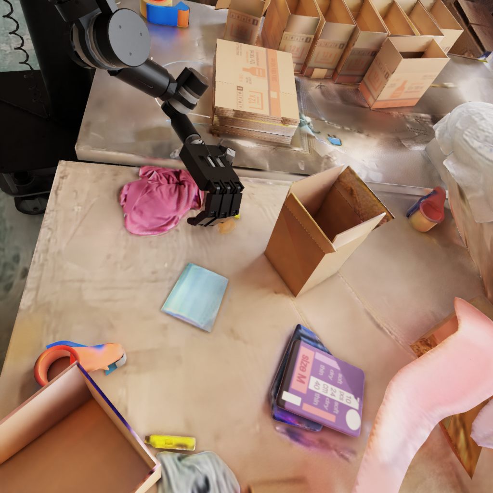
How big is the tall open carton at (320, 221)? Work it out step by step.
Physical size: about 31.5 cm
Edge pixels: (271, 264), (365, 183)
Apparent size = sqrt((365 - 271)^2 + (264 - 183)^2) = 124 px
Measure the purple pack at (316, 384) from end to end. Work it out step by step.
Physical size: about 19.6 cm
Edge pixels: (283, 371), (362, 403)
Apparent size = sqrt((362 - 283)^2 + (403 - 371)^2) = 85 px
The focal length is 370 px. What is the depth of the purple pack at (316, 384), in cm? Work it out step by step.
Depth = focal length * physical size / apparent size = 370 * 19.6 / 85 = 85.3 cm
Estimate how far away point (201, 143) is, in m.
0.955
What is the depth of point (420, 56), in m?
1.342
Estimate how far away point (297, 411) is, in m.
0.806
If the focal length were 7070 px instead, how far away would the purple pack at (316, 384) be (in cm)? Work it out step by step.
Depth = focal length * physical size / apparent size = 7070 * 19.6 / 85 = 1630.3 cm
